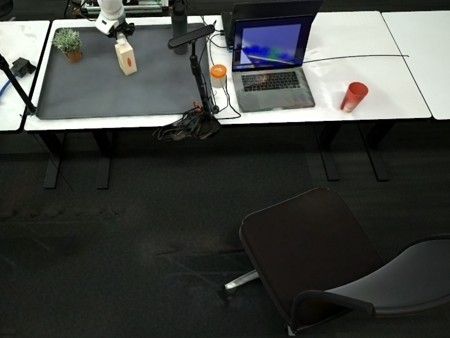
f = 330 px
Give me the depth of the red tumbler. The red tumbler sits about 1.40m away.
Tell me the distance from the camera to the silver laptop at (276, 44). I'd say 1.54m.
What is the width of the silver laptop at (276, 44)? Best guess: 0.35m.
